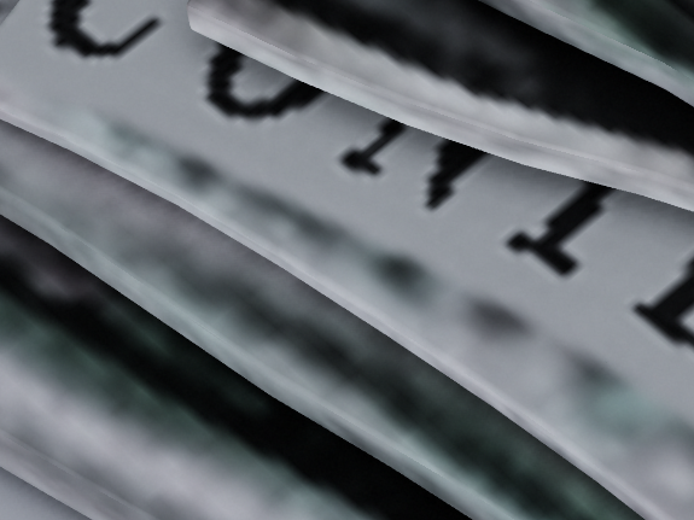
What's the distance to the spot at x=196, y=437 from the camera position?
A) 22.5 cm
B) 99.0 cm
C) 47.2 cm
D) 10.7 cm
C

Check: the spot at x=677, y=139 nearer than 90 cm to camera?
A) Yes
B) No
A

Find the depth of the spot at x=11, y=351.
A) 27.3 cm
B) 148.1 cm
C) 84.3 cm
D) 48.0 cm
D

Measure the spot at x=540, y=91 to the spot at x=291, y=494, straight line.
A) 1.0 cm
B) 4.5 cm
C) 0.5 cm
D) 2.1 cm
B

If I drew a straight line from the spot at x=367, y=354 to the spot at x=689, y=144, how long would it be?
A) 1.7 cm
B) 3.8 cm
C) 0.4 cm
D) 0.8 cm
B

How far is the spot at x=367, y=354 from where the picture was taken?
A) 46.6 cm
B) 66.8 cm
A

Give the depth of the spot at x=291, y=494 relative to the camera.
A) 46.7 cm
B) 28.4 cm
A

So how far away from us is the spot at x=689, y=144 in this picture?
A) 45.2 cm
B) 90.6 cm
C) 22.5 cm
A

